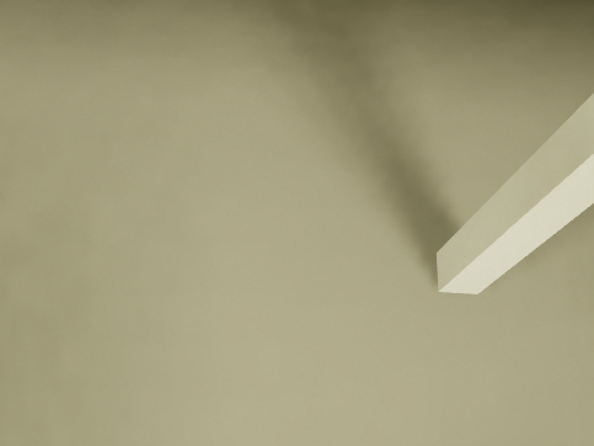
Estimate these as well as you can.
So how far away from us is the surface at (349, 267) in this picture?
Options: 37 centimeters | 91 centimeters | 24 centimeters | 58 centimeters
91 centimeters
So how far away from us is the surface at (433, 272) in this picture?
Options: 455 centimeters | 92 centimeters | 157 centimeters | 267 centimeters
92 centimeters
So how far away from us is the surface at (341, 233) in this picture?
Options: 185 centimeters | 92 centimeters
92 centimeters
